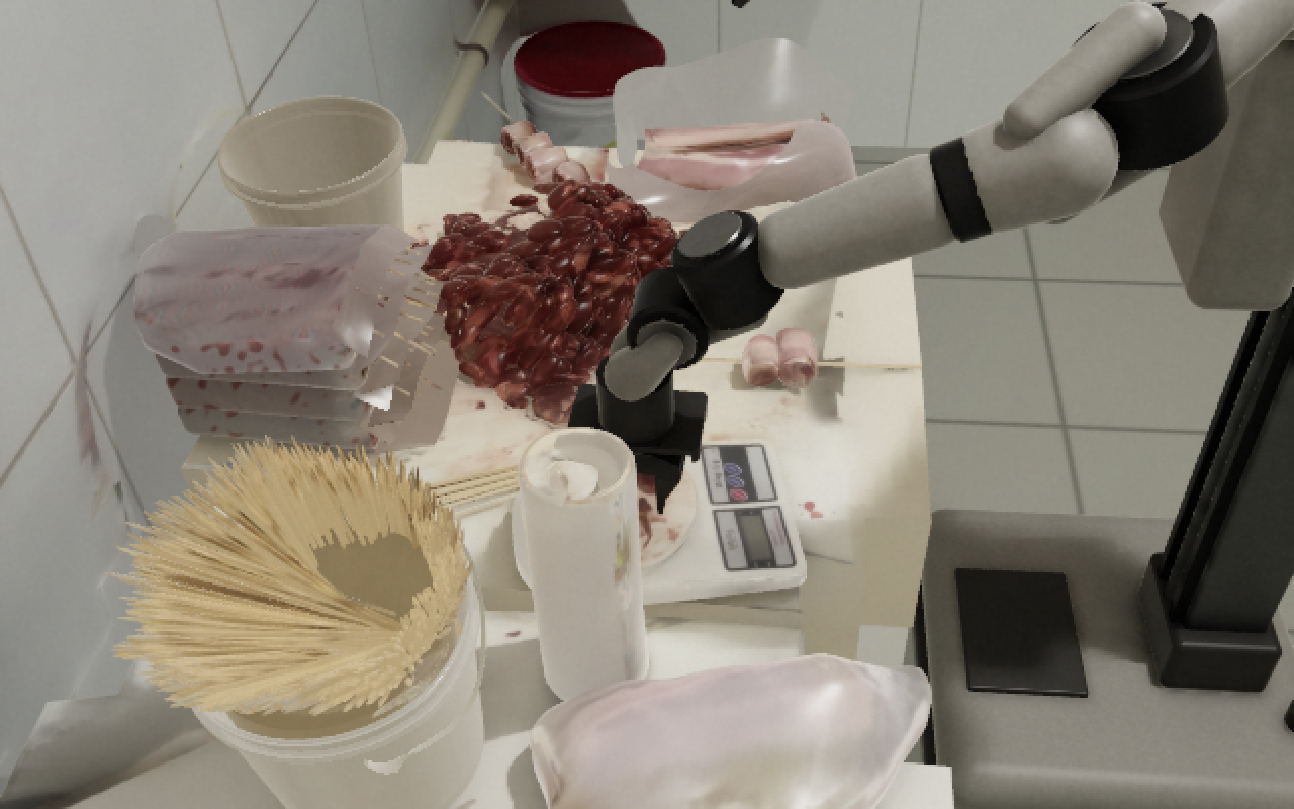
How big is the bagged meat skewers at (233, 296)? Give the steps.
Actual size ≈ 23.3 cm
Edge pixels: (135, 292), (402, 303)
Apparent size = sqrt((402 - 135)^2 + (303 - 292)^2) = 267 px
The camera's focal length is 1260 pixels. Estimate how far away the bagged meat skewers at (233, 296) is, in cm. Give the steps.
Depth = focal length * actual size / apparent size = 1260 * 23.3 / 267 = 110.0 cm
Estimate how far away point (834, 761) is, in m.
0.839
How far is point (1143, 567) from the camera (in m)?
1.734
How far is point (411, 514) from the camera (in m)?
0.850
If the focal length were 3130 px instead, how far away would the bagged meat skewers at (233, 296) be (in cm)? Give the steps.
Depth = focal length * actual size / apparent size = 3130 * 23.3 / 267 = 273.1 cm
